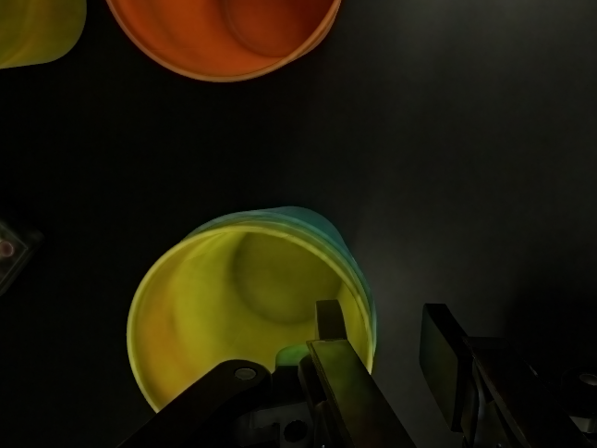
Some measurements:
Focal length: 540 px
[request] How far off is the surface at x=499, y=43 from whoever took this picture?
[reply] 23.6cm
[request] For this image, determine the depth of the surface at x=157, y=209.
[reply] 26.9cm
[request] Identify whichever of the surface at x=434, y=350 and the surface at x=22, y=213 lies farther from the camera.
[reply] the surface at x=22, y=213
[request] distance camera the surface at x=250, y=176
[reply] 26.0cm
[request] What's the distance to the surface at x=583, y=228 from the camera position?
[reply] 24.7cm
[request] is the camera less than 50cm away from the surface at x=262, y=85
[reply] yep
